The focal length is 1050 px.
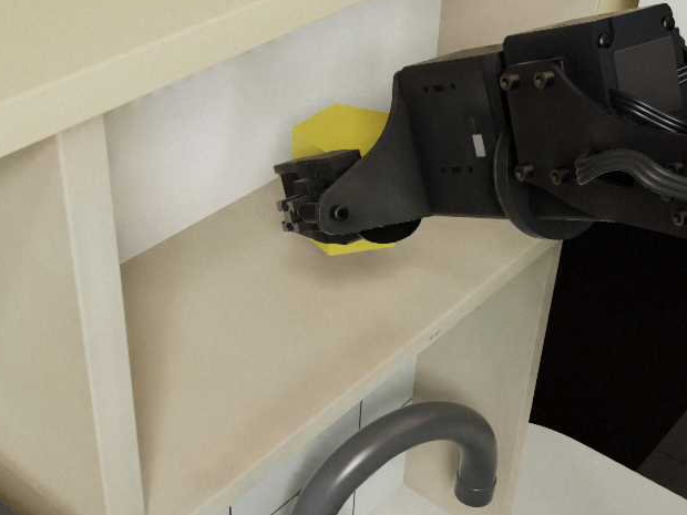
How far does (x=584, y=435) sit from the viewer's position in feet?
4.839

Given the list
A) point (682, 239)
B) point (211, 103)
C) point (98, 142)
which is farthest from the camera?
point (682, 239)

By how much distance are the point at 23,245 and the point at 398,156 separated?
4.89 inches

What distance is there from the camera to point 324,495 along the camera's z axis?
482 mm

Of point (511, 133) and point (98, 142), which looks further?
point (511, 133)

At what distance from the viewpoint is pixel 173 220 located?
15.37 inches

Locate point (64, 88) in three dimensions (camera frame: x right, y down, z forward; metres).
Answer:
(-0.051, -0.031, 0.191)

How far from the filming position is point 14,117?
185 mm

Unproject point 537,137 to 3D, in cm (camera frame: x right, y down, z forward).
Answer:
(4.8, -2.9, 26.1)

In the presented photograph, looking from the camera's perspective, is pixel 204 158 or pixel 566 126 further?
pixel 204 158

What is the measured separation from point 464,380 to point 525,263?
188mm

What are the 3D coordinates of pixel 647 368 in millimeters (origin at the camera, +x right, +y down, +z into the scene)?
(456, 166, 1600)

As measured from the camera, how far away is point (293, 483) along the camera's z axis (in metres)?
0.537

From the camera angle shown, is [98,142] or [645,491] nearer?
[98,142]

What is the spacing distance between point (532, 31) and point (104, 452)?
14.8 centimetres

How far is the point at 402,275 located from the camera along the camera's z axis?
0.378 m

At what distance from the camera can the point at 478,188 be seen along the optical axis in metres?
0.298

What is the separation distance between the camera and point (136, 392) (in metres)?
0.321

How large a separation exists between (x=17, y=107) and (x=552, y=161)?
0.432ft

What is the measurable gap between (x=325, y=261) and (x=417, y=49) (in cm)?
14.0

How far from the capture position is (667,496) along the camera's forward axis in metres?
0.650

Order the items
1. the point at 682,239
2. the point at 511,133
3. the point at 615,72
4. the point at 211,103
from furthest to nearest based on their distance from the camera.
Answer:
the point at 682,239, the point at 211,103, the point at 511,133, the point at 615,72

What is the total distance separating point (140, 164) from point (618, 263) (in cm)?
156.0
